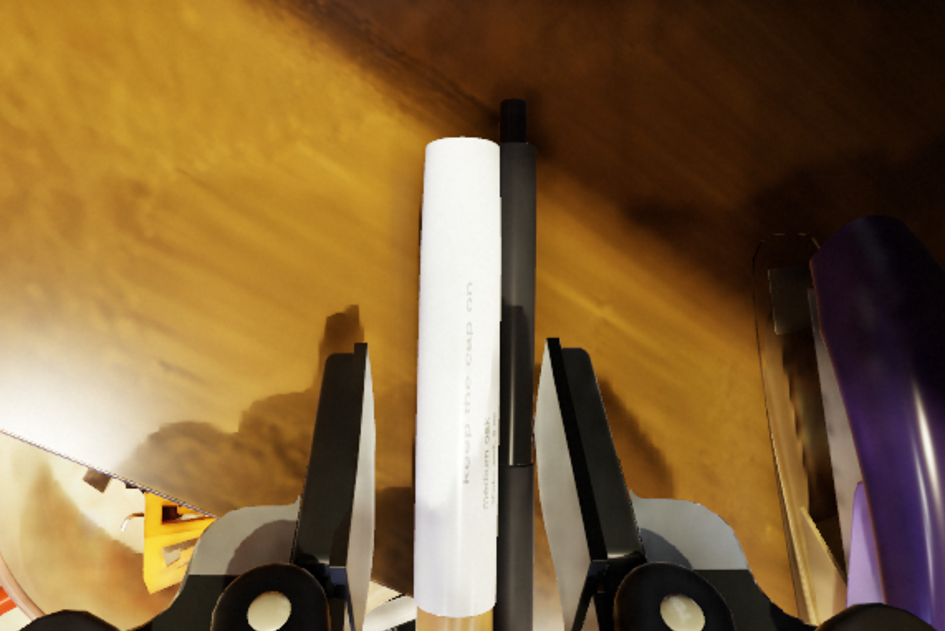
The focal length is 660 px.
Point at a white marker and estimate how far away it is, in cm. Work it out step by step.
Position in the image: (460, 332)
Opposite edges: (454, 617), (462, 137)
Size in pixels = sqrt((462 - 454)^2 + (617 - 137)^2) = 480 px
Physical size: about 9.3 cm
Distance = focal length * physical size / size in pixels = 660 * 9.3 / 480 = 12.8 cm
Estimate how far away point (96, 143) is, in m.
0.118
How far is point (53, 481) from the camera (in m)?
0.203
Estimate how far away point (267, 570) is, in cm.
7.1
